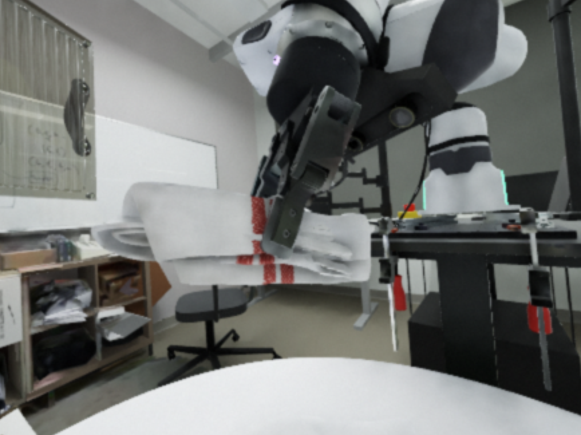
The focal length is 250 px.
- The white tea towel seen at (208,218) — depth?
[1] 0.240 metres [2] 0.398 metres [3] 0.144 metres
- 3
- Where along the depth axis is the point at (469,403), counting from the camera?
[1] 0.164 metres [2] 0.249 metres [3] 0.380 metres
- 3
- Say the depth of the point at (475,288).
[1] 1.085 metres [2] 0.500 metres
- 2
